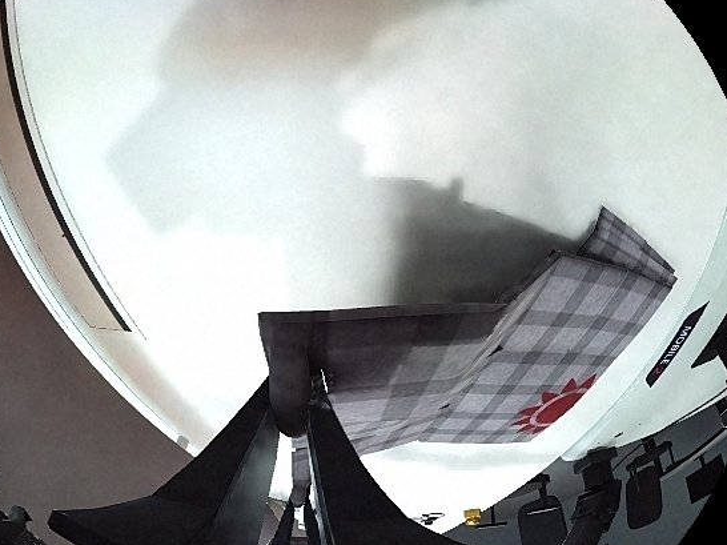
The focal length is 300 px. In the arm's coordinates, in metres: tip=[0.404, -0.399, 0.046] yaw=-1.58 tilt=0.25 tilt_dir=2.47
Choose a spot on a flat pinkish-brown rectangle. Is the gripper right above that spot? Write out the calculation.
Flat pinkish-brown rectangle: pixel (32, 201)
Where the gripper would land: (331, 252)
Gap right in the picture ≈ -0.287 m
Gap up in the picture ≈ 0.031 m
Picture right, in the arm's axes = (cos(yaw), sin(yaw)) = (cos(-1.58), sin(-1.58)) = (-0.009, -1.000)
Picture up, in the arm's axes = (-sin(yaw), cos(yaw)) = (1.000, -0.009)
Move = gap right × picture right + gap up × picture up = -0.287 × (-0.009, -1.000) + 0.031 × (1.000, -0.009) = (0.034, 0.287) m
Target = tip + move = (0.404, -0.399) + (0.034, 0.287) = (0.438, -0.112) m
Length of the move = √(0.034² + 0.287²) = 0.289 m
Lined up (within 0.02 m)? 0.289 ≥ 0.02, so no
